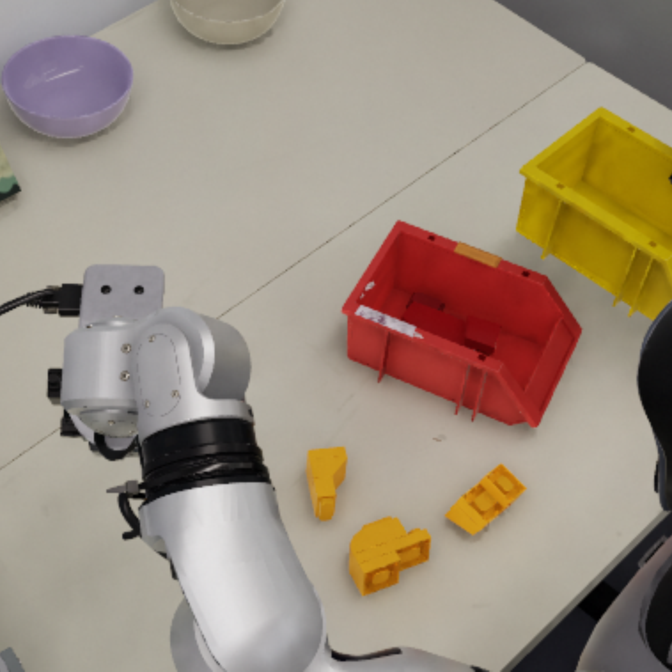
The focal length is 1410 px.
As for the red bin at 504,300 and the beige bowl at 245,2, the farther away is the beige bowl.
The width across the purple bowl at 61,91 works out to 0.13 meters.
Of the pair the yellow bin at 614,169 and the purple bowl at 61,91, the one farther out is the purple bowl.
